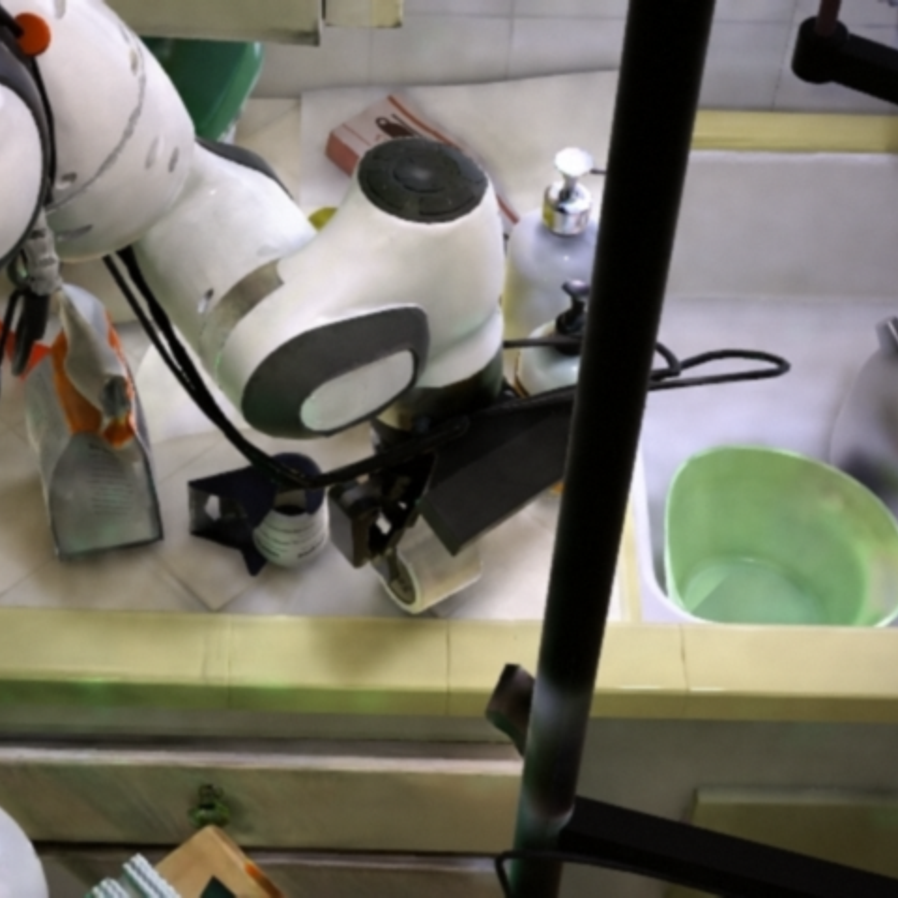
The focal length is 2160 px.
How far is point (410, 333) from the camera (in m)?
1.146
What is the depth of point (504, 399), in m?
1.264
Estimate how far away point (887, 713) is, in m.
1.423
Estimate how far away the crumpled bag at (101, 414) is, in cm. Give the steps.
Actual size ≈ 8.3 cm
Opposite edges: (28, 433), (142, 404)
Size in the image = sqrt((142 - 28)^2 + (433 - 404)^2) = 118 px
Distance = focal length * actual size / size in the image = 2160 * 8.3 / 118 = 151.9 cm
